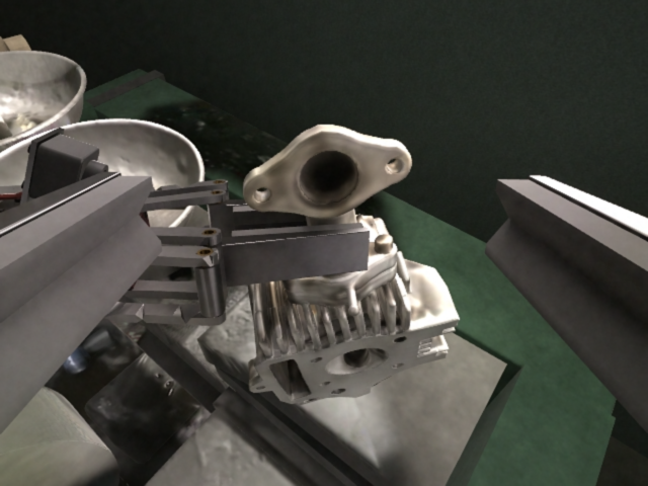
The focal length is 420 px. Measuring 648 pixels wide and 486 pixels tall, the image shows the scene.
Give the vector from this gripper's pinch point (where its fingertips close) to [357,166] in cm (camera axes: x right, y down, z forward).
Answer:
(1.2, -1.5, 3.7)

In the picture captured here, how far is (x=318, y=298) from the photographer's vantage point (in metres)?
0.222

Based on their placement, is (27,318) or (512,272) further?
(512,272)

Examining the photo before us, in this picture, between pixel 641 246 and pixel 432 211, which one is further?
pixel 432 211

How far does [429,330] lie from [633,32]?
0.783 m

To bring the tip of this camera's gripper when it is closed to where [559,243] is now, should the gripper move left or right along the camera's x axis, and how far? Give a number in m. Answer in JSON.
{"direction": "right", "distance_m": 0.043}

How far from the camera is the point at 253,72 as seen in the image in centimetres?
138.5

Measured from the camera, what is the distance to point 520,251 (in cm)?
9.2

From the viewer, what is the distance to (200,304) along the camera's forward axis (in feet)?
0.541

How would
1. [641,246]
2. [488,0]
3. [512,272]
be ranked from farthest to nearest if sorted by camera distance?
[488,0] > [512,272] > [641,246]

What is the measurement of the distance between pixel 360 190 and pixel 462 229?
1.141 metres

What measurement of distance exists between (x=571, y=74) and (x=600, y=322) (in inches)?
36.87

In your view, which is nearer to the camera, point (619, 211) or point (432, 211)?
point (619, 211)

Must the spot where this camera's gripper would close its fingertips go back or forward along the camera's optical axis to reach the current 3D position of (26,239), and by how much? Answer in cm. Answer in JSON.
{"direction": "back", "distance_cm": 5.7}

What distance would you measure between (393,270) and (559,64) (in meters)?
0.817

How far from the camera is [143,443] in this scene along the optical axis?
3.937 feet

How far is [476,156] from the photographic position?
1057mm

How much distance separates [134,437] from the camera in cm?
114.5

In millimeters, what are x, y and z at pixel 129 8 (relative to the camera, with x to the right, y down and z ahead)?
(-750, -902, 1607)

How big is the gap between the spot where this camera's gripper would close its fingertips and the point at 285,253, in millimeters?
71

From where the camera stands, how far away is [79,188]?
8.4cm

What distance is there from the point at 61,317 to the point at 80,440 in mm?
200

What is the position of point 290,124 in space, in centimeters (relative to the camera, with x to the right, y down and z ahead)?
(-11.6, -40.7, 142.7)

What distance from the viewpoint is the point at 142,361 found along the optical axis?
126.1cm

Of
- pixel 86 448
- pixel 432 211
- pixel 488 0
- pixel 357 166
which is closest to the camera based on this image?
pixel 357 166

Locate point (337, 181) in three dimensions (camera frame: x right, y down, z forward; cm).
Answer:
(0.6, -2.5, 16.9)

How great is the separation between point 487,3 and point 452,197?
1.630 ft
